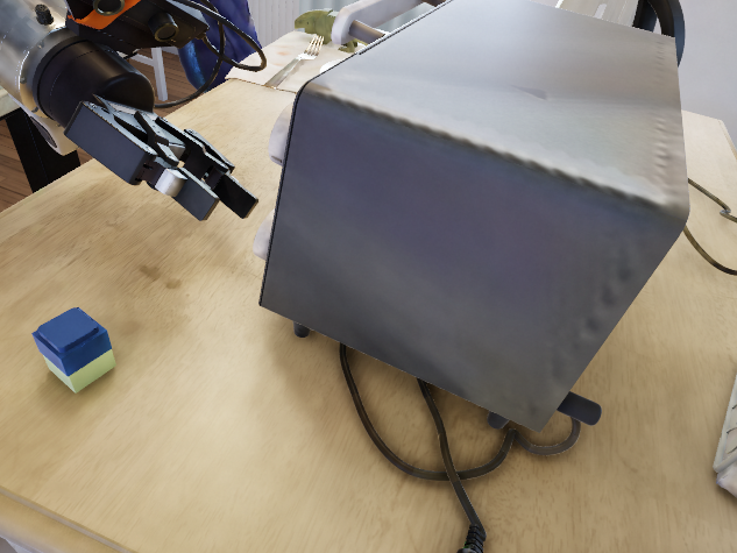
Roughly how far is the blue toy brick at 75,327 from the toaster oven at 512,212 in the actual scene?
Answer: 0.284 m
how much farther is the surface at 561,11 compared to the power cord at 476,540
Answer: 0.189 m
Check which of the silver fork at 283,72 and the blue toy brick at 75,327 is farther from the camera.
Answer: the silver fork
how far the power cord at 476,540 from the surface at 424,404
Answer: 0.102 m
